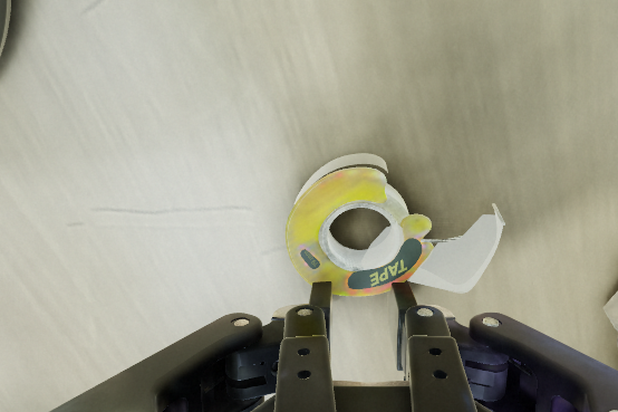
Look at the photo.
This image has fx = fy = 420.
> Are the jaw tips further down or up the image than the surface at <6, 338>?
Up
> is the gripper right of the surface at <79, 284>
Yes
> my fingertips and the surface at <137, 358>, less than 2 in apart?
No
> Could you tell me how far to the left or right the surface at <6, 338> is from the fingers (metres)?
0.161 m to the left
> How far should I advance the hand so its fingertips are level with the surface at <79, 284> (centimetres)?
0.7 cm
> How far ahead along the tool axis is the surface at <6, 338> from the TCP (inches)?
0.5 in
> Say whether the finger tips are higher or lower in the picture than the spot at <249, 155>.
Lower
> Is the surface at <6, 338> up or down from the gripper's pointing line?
Down
